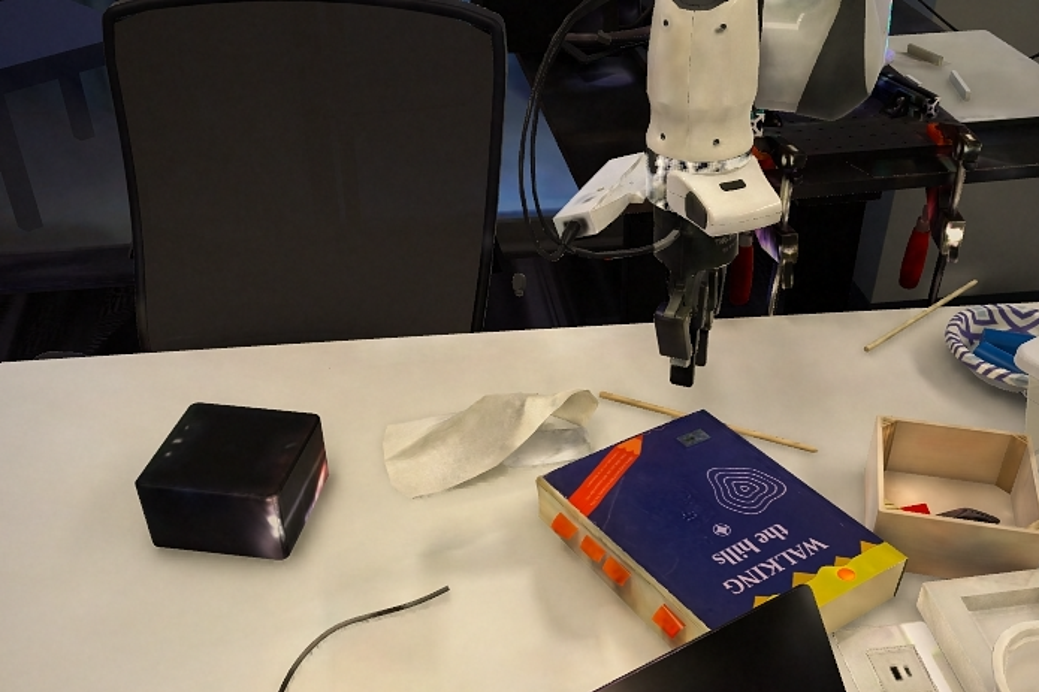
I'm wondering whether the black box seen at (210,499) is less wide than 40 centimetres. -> Yes.
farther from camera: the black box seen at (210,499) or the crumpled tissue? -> The crumpled tissue.
